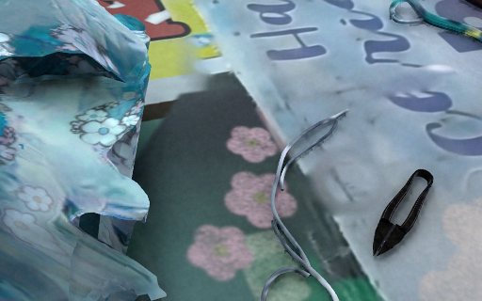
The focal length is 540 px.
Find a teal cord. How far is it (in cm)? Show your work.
Pixel: (477, 32)
Opposite edges: (389, 7), (477, 28)
Apparent size = √((477 − 389)² + (28 − 7)²) = 90 px
True size ≈ 10.4 cm
Depth = focal length × true size ÷ apparent size = 540 × 10.4 ÷ 90 = 62.4 cm
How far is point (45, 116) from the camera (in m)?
0.249
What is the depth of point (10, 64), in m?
0.240
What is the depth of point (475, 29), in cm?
62.5
